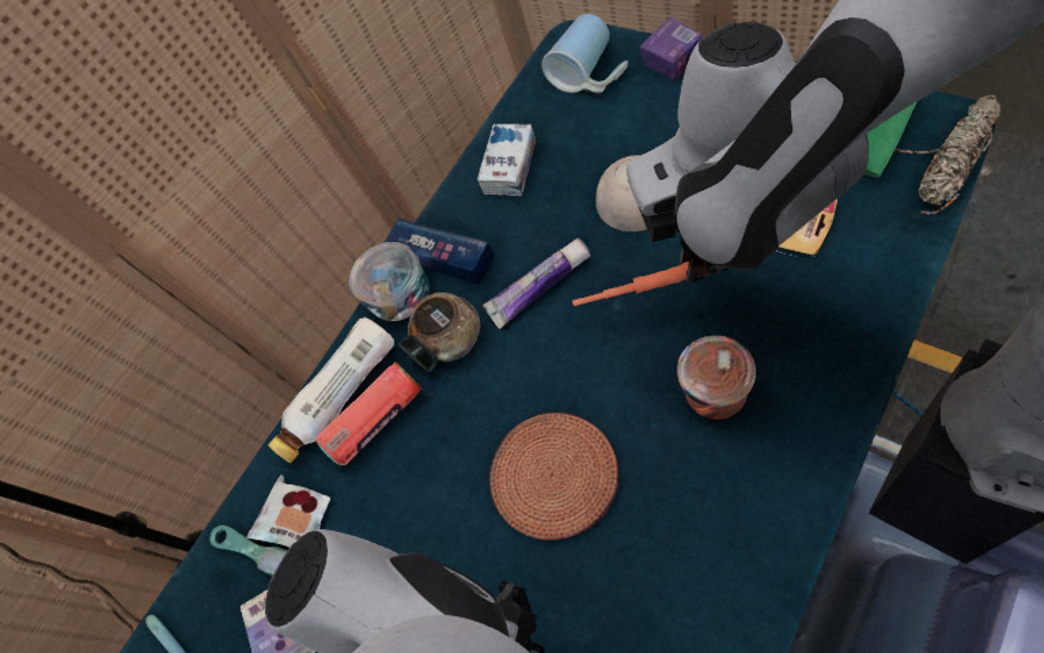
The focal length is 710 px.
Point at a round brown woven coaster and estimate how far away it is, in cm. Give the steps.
Position in the image: (568, 476)
Endpoints: (508, 522), (599, 431)
Apparent span = √((599 - 508)² + (522 - 431)²) = 129 px
Actual span ≈ 16.0 cm
Distance = focal length · actual span / apparent span = 710 · 16.0 / 129 = 88.1 cm
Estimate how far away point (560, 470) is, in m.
0.891
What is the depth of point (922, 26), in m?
0.405
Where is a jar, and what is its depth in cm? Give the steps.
Position in the image: (457, 317)
Endpoints: (418, 302), (473, 346)
Apparent span = √((473 - 418)² + (346 - 302)²) = 70 px
Actual span ≈ 9.8 cm
Distance = focal length · actual span / apparent span = 710 · 9.8 / 70 = 99.4 cm
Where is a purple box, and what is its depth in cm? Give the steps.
Position in the image: (668, 55)
Endpoints: (656, 70), (681, 23)
Apparent span = √((681 - 656)² + (70 - 23)²) = 53 px
Actual span ≈ 8.4 cm
Distance = focal length · actual span / apparent span = 710 · 8.4 / 53 = 112.5 cm
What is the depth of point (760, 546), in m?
0.802
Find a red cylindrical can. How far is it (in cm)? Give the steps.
Position in the image: (360, 422)
Endpoints: (326, 455), (409, 374)
Apparent span = √((409 - 326)² + (455 - 374)²) = 116 px
Actual span ≈ 15.0 cm
Distance = focal length · actual span / apparent span = 710 · 15.0 / 116 = 91.8 cm
